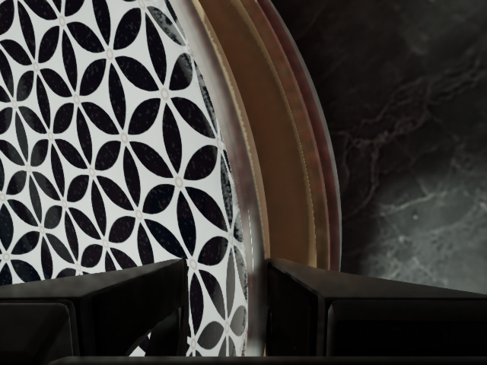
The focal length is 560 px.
The pink plate at (286, 36) is on the left or the right of the end effector? Tell me briefly.
I'd say right.
Would the hand remain short of the pink plate at (286, 36) following a 3 cm forward move along its axis? (Y/N)
N.
